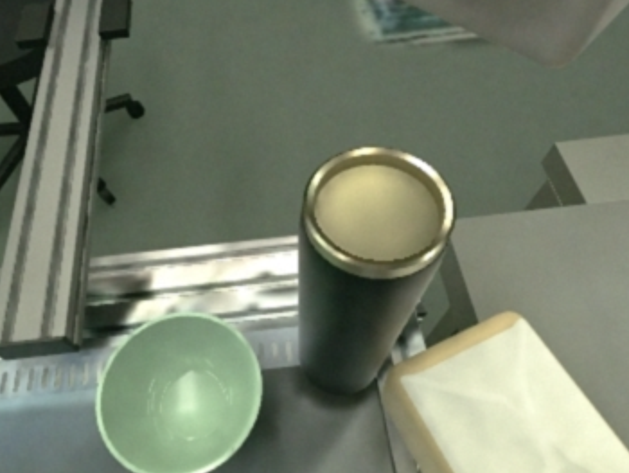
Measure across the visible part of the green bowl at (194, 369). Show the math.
Physical size ~ 10.8 cm
Opposite edges: (107, 361), (249, 431)
Size in pixels = sqrt((249 - 107)**2 + (431 - 361)**2) = 158 px
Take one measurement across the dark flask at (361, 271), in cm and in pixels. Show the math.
Physical size ~ 6.0 cm
Opposite edges: (298, 271), (436, 271)
Size in pixels = 436 - 298 = 138 px
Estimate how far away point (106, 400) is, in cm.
30.2
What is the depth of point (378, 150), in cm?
19.0
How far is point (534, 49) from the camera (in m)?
0.079
